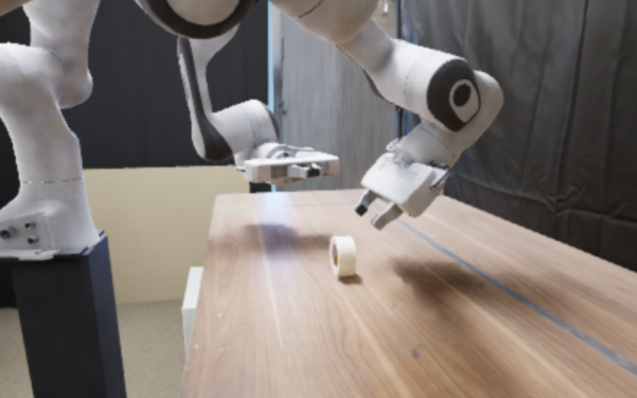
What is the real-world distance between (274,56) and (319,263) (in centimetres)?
195.9

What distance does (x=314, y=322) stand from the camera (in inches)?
21.71

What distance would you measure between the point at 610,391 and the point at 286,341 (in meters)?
0.343

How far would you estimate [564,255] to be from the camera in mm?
809

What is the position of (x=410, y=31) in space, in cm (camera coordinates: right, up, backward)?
(32.2, 59.2, -149.7)

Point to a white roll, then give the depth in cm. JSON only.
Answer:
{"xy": [339, 244], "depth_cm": 68.1}

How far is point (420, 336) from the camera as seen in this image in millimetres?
518

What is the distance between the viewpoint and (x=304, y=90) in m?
2.555

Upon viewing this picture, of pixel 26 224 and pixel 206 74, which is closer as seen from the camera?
pixel 26 224

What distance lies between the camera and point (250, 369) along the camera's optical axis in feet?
1.471

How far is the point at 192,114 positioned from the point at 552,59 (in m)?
0.782

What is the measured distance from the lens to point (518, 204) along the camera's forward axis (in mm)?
1022

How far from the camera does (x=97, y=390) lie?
87.2 centimetres

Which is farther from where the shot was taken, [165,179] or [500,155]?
[165,179]

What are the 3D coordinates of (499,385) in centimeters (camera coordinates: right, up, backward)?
(18.5, -19.1, -42.7)

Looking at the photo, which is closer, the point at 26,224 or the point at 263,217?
the point at 26,224

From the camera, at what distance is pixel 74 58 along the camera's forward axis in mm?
802

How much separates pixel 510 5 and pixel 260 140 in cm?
70.1
